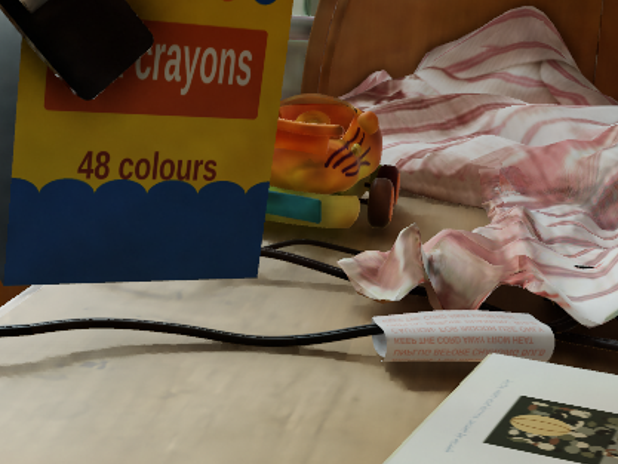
Say which is nearer to the lens: the red striped cloth at pixel (589, 151) or the surface at (177, 358).
A) the red striped cloth at pixel (589, 151) B) the surface at (177, 358)
-> B
How much is the distance from the surface at (463, 49) to the red striped cloth at pixel (589, 151)?
A) 60.7 inches B) 6.2 inches C) 28.3 inches D) 13.2 inches
-> D
From where this photo was taken, how far away is the surface at (42, 184)?
A) 5.1 inches B) 9.0 inches
-> B
distance the surface at (538, 341) and the surface at (390, 25)
A) 44.6 inches B) 26.0 inches
-> B
From the camera, how far is the surface at (483, 119)?
A) 81.8 inches B) 16.2 inches C) 47.7 inches D) 27.8 inches
-> D
